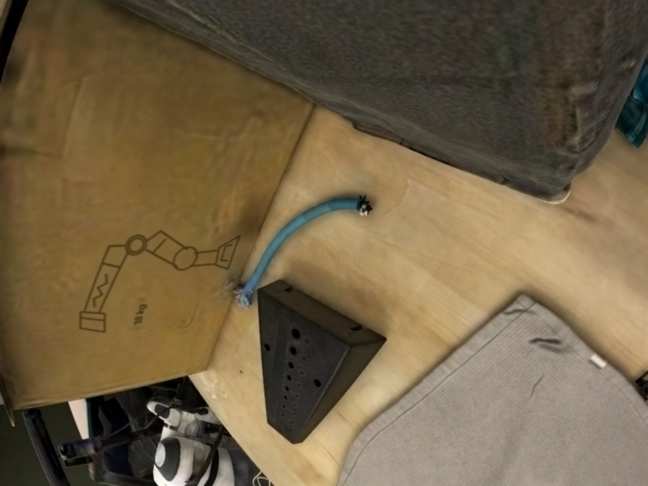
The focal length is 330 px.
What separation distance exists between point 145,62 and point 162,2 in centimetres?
12.9

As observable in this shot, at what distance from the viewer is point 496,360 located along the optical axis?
0.252 metres

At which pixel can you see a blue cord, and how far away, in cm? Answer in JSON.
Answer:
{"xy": [293, 223], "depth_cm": 37.7}

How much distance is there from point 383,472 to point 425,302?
0.202 metres

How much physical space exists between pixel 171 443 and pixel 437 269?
0.527m

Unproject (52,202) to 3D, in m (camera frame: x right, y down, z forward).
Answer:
(-0.220, -0.033, 0.207)

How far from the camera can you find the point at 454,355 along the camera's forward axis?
0.270 metres

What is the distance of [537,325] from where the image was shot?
0.230 metres

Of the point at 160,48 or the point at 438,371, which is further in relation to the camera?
the point at 438,371

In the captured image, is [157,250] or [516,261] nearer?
[516,261]

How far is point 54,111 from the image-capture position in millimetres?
175

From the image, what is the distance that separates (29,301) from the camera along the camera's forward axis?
221mm

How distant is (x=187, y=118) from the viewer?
0.267 m

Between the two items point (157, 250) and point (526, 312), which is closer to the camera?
point (526, 312)

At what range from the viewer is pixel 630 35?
2.54 inches

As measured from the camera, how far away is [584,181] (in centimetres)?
21.3

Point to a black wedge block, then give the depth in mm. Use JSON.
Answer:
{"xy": [307, 349], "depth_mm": 325}

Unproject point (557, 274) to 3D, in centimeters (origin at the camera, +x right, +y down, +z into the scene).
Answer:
(19.2, 2.6, 22.7)
